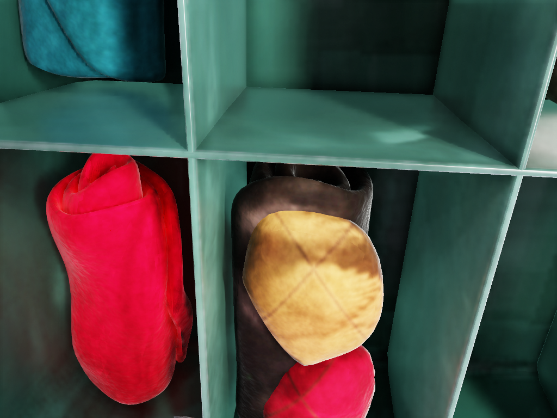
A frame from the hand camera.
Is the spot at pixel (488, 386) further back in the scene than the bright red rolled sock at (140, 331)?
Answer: Yes
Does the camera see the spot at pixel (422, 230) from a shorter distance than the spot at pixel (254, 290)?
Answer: No
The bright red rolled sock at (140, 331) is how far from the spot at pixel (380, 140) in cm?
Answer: Roughly 8.5 centimeters
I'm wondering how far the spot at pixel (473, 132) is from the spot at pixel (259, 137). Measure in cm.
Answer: Roughly 4.8 centimeters
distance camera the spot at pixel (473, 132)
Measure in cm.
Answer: Roughly 9.7 centimeters
